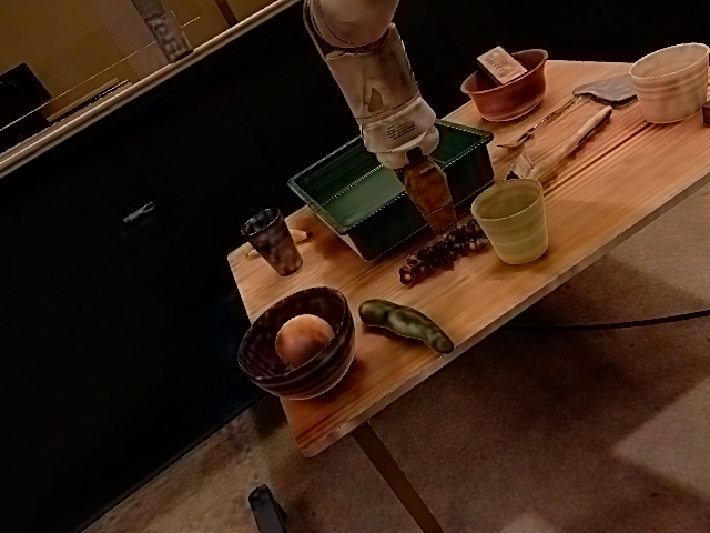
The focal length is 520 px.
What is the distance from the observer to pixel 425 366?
0.564 meters

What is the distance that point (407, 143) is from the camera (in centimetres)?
57.7

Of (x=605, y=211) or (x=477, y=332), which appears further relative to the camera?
(x=605, y=211)

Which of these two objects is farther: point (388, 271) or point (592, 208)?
point (388, 271)

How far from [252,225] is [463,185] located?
35.0 centimetres

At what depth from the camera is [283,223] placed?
834 mm

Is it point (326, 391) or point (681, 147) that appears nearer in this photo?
point (326, 391)

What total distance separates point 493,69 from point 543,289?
519 mm

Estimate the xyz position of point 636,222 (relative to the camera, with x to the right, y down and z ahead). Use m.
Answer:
(0.321, -0.050, 0.592)

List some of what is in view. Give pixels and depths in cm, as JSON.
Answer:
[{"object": "cream round container", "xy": [667, 91], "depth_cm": 68.5}, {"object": "dark round container", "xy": [265, 359], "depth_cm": 64.4}, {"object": "reddish-brown bowl", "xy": [503, 109], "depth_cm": 91.9}, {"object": "green cup", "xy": [510, 230], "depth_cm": 58.8}, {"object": "dark purple grapes", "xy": [458, 249], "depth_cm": 68.8}, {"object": "dark grey cup", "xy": [275, 233], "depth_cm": 82.0}]

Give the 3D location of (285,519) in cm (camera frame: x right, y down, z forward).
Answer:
(-13.8, 50.4, 103.5)

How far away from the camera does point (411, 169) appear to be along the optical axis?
1.967ft

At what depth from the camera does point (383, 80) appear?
55.0cm

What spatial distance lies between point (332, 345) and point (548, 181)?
411 millimetres

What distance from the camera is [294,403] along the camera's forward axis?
61.4cm

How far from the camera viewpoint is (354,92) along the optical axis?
566 millimetres

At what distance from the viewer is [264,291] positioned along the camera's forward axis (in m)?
0.867

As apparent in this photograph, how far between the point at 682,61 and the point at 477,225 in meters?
0.382
